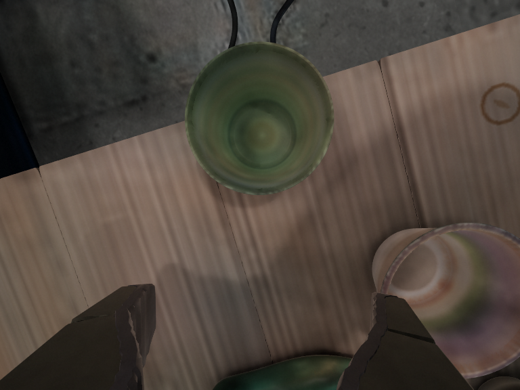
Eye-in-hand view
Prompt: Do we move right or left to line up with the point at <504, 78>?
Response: right

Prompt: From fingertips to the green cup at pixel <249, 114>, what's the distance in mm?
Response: roughly 136 mm

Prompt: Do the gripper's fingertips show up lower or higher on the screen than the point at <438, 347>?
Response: higher

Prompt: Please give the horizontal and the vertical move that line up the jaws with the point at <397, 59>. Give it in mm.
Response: right by 105 mm, up by 149 mm

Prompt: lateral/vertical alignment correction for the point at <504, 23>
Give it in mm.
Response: right by 181 mm, up by 174 mm

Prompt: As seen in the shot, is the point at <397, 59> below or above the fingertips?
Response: above

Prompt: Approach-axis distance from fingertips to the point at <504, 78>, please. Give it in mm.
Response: roughly 79 mm

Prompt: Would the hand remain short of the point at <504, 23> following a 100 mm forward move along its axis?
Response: no

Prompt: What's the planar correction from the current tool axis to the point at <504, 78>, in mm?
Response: right by 185 mm, up by 135 mm

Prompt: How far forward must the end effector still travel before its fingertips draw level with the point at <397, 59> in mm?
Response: roughly 81 mm

